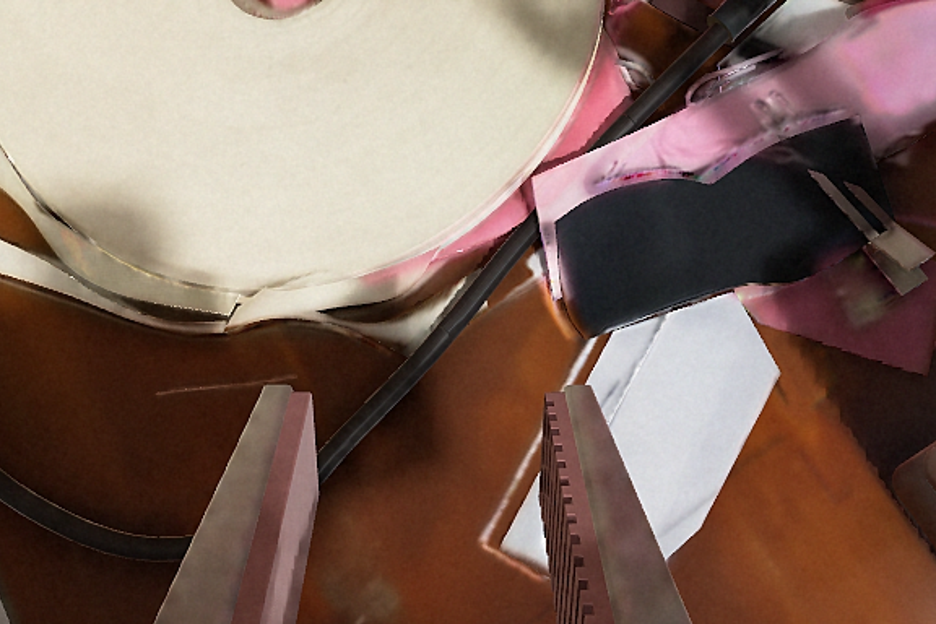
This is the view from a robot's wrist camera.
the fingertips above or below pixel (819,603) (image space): Above
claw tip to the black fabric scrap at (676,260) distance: 5 inches
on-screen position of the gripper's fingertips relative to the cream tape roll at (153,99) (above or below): Below
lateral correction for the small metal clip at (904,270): Right
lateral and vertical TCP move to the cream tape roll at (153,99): 3 inches to the left, then 1 inch up
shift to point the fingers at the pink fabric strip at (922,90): 5 inches to the right, then 1 inch up
